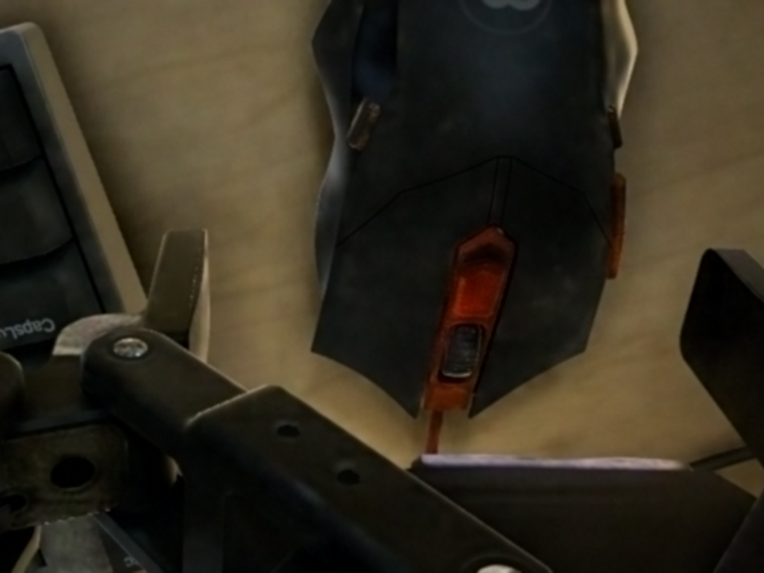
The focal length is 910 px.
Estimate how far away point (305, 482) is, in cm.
8.6
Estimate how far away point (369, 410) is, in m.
0.25
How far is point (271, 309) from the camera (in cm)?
23.2
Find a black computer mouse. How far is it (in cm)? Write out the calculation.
Position in the image: (500, 200)
Edge pixels: (317, 209), (625, 209)
Apparent size = 625 - 317 = 308 px
Real size ≈ 6.5 cm
Depth = focal length × real size / apparent size = 910 × 6.5 / 308 = 19.2 cm
